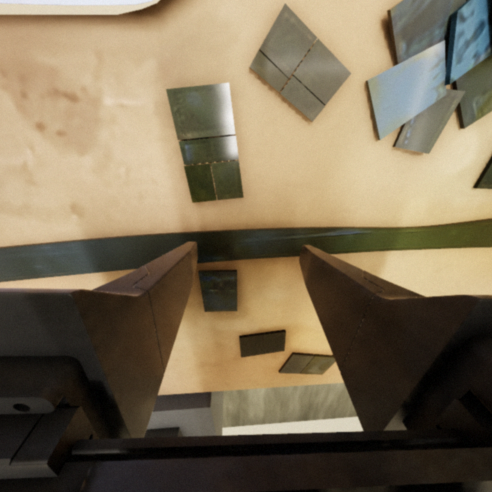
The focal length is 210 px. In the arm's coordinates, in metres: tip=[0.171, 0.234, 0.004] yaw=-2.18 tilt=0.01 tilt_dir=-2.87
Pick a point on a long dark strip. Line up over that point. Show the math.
Long dark strip: at (45, 261)
Going straight down, the gripper lands at: (247, 236)
Offset right in the image ≈ -0.126 m
Offset up in the image ≈ -0.021 m
Image right, in the arm's axes = (cos(yaw), sin(yaw)) = (cos(-2.18), sin(-2.18)) = (-0.572, -0.820)
Image up, in the arm's axes = (-sin(yaw), cos(yaw)) = (0.820, -0.572)
Move = offset right × image right + offset up × image up = -0.126 × (-0.572, -0.820) + (-0.021) × (0.820, -0.572) = (0.055, 0.115) m
Target = tip + move = (0.171, 0.234) + (0.055, 0.115) = (0.226, 0.349) m
Distance to move = √(0.055² + 0.115²) = 0.127 m
Lined up already (within 0.02 m)? 0.127 ≥ 0.02, so no
